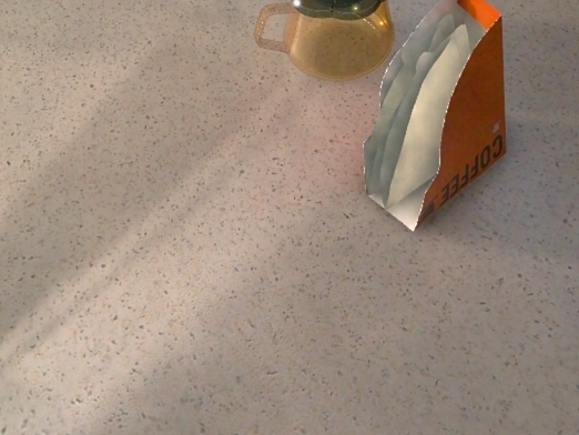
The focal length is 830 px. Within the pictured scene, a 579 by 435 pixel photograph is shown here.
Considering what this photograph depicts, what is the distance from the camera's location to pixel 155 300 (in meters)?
0.654

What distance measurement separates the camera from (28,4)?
0.861 metres

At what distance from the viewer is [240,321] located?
2.100ft

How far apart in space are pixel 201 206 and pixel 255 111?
0.114 m

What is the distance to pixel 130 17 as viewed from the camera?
0.843m

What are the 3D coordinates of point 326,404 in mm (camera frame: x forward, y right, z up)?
(598, 27, -135)

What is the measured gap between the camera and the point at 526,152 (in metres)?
0.721

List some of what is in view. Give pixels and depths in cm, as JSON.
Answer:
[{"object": "orange coffee filter stand", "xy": [485, 139], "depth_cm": 68.4}]

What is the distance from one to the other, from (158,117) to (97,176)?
3.25 inches

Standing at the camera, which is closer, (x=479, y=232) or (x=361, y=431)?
(x=361, y=431)

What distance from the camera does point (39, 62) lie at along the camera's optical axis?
0.812 meters

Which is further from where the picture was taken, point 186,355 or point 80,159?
point 80,159

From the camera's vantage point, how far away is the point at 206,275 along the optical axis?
0.665 metres

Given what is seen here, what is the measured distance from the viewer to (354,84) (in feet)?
2.544

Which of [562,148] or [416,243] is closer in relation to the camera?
[416,243]

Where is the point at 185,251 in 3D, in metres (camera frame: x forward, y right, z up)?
(0.679, -0.085, -0.028)

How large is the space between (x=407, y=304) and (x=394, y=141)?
129 mm

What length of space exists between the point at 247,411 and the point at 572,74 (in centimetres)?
43.0
